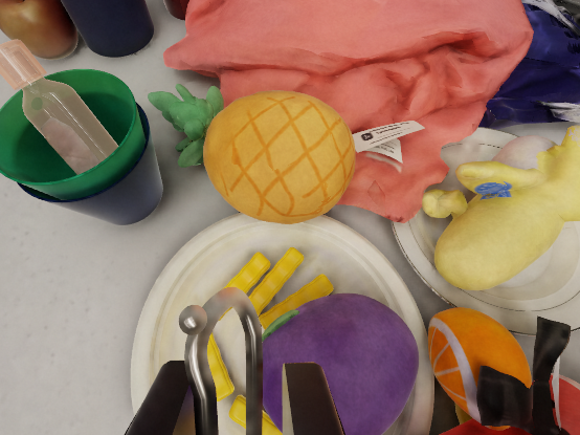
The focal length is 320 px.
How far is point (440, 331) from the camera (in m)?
0.181
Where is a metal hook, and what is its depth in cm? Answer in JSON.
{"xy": [197, 326], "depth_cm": 4.2}
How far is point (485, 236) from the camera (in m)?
0.193
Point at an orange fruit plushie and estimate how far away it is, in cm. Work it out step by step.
Position in the image: (493, 384)
Edge pixels: (488, 427), (500, 324)
Span in pixels = √((500 − 488)² + (427 − 324)²) = 104 px
Real span ≈ 4.9 cm
Depth = focal length × real span ÷ span in pixels = 320 × 4.9 ÷ 104 = 15.1 cm
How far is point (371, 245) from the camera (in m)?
0.220
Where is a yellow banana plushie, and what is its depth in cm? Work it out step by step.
Position in the image: (518, 234)
Edge pixels: (496, 154), (544, 253)
Span in pixels = √((544 − 496)² + (253 − 154)²) = 110 px
Real span ≈ 6.9 cm
Depth = focal length × real span ÷ span in pixels = 320 × 6.9 ÷ 110 = 20.1 cm
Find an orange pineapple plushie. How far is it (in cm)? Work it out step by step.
Position in the image: (249, 165)
Edge pixels: (259, 219), (291, 91)
Span in pixels = √((291 − 259)² + (219 − 91)²) = 132 px
Real span ≈ 8.1 cm
Depth = focal length × real span ÷ span in pixels = 320 × 8.1 ÷ 132 = 19.6 cm
